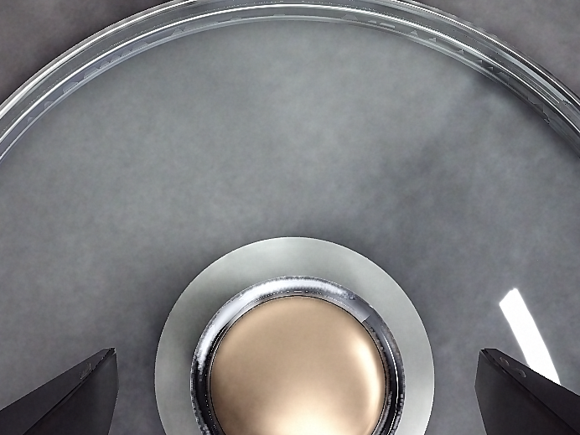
(1) The point at (573,68) — depth?
Solution: 0.203 m.
(2) The point at (439,3) — depth?
Solution: 0.207 m.
(3) State whether the point at (439,3) appears left or right of the gripper.
Solution: Right.
(4) My hand camera: how far up or down to the point at (439,3) from my aim?
Solution: Up by 0.071 m.
(5) Gripper vs the point at (573,68) in the camera picture: move up or move down to point straight at it?
Solution: Up.
(6) How far left or right of the fingertips is the point at (573,68)?
Solution: Right by 0.089 m.
